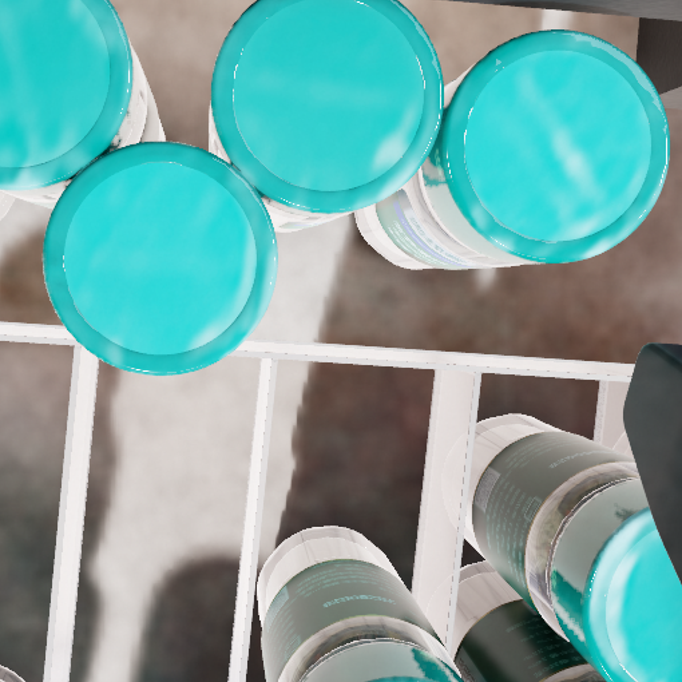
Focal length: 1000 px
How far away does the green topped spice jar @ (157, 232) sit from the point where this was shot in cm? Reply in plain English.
Depth: 17.3cm.

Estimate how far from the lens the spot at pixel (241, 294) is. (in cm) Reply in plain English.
The spot at pixel (241, 294) sits about 17.6cm away.

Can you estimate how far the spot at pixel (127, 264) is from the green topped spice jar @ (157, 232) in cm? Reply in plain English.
They're about 0.8cm apart.

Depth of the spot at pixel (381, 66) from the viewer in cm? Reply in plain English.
I'd say 17.7cm.

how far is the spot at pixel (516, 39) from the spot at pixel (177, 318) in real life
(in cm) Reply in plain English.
The distance is about 7.8cm.

